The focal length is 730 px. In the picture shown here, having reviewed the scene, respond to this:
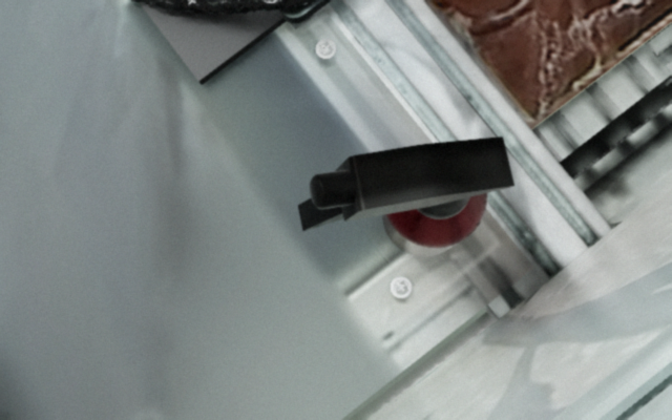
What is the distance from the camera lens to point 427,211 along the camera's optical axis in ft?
1.021

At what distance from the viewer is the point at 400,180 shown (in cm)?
26.2

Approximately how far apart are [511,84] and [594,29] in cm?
6.3

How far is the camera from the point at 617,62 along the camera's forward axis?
0.453 m

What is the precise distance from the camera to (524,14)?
460mm

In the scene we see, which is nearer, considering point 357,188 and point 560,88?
point 357,188

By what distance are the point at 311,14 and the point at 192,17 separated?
0.076 meters

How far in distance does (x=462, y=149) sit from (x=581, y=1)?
0.787 ft

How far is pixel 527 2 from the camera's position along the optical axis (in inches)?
18.13

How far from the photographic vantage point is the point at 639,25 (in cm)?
45.5

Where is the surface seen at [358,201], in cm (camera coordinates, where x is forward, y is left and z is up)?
(25.9, -0.8, 0.3)

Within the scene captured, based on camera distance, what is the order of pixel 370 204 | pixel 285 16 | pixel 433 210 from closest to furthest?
1. pixel 370 204
2. pixel 433 210
3. pixel 285 16

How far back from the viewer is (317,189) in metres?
0.258

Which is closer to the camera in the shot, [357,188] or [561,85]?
[357,188]

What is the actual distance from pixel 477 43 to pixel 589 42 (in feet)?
0.229

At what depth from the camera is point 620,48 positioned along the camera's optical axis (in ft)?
1.489

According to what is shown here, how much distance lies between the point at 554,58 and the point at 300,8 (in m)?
0.162

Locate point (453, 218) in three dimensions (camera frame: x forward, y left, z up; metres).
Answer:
(0.328, -0.053, -0.004)

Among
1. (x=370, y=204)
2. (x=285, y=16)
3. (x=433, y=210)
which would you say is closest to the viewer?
(x=370, y=204)

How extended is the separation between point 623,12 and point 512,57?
0.245ft

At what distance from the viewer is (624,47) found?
454 millimetres

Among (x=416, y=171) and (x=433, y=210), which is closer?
(x=416, y=171)

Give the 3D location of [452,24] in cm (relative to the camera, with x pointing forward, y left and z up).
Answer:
(46.2, -7.4, 11.8)
